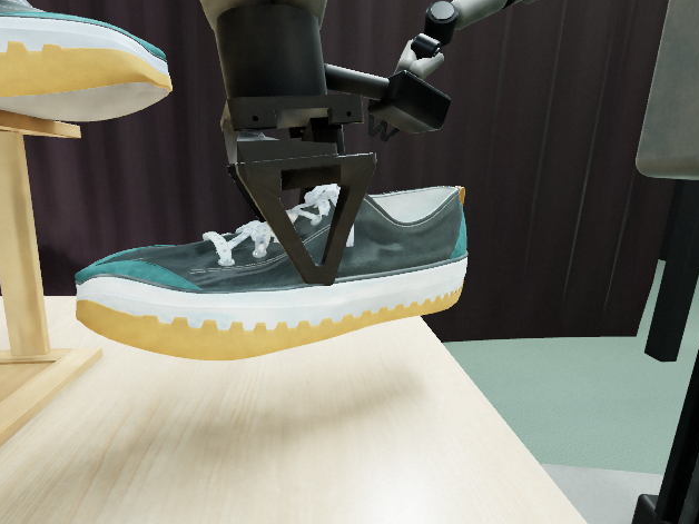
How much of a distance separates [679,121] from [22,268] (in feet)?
2.11

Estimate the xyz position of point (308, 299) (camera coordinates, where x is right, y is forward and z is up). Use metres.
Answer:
(-0.022, 0.197, -0.021)

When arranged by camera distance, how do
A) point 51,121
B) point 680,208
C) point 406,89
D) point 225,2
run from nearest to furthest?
point 225,2, point 406,89, point 51,121, point 680,208

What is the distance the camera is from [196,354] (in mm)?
181

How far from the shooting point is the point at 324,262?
19.6cm

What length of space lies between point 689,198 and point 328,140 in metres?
1.91

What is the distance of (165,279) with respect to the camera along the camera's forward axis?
0.586 ft

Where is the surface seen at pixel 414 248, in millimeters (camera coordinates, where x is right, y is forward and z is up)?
(45, 233, 9)

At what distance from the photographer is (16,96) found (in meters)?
0.17

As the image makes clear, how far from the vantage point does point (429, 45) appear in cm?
67.2

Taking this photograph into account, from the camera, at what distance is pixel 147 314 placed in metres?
0.17

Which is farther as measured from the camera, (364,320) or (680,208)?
(680,208)

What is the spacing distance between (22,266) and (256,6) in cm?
26.5

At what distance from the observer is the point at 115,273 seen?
179mm

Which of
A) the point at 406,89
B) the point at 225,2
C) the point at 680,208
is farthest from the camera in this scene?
the point at 680,208

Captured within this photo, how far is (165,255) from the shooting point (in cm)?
19.7

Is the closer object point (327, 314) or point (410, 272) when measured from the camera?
point (327, 314)

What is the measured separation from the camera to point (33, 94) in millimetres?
175

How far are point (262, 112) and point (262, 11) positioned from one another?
0.06m

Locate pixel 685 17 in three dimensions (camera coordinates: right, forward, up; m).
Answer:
(0.379, 0.353, 0.277)

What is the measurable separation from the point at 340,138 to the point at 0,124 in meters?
0.19

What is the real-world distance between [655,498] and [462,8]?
928 mm

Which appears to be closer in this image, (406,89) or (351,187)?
(351,187)
